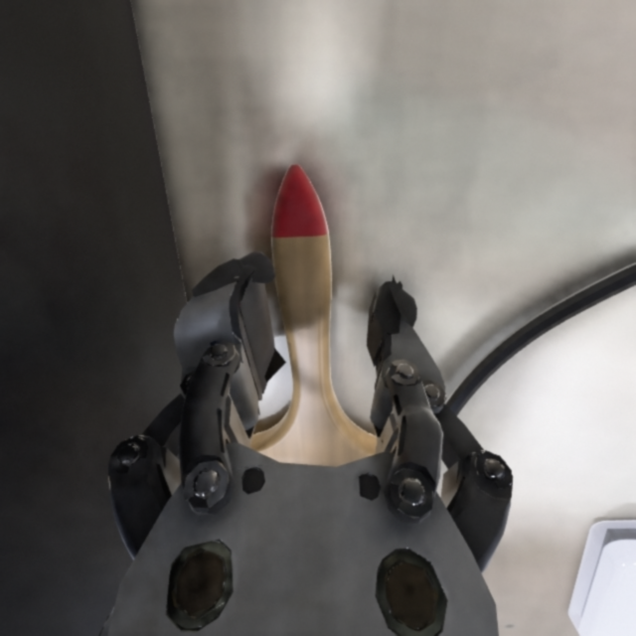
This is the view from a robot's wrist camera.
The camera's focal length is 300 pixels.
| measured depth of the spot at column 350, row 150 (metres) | 0.112 |
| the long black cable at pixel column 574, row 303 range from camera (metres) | 0.117 |
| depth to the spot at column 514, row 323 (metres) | 0.135 |
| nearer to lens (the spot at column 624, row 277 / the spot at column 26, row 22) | spot at column 26, row 22 |
